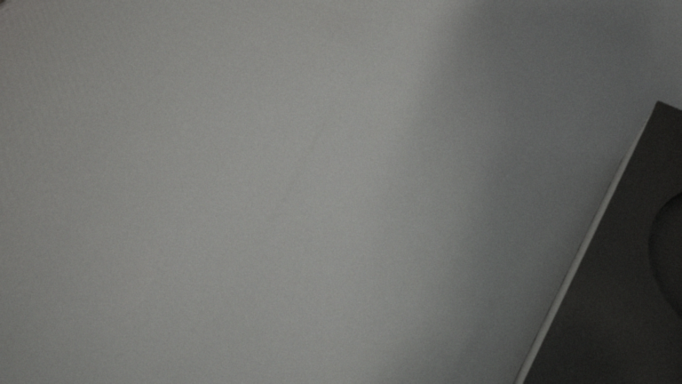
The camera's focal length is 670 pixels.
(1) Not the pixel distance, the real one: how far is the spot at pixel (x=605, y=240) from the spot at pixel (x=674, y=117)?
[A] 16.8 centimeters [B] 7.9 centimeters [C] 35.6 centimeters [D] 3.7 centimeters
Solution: B
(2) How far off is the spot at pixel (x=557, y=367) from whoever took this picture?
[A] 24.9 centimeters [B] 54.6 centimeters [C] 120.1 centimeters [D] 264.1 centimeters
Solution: A
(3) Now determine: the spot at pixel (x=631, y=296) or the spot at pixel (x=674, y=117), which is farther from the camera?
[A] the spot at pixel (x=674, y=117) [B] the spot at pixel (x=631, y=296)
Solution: A
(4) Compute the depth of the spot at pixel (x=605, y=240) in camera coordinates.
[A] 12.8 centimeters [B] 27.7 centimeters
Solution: B
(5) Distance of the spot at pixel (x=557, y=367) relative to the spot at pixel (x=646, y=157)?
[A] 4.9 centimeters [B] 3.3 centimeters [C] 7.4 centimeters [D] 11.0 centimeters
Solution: D
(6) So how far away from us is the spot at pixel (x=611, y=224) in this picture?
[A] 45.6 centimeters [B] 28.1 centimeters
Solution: B
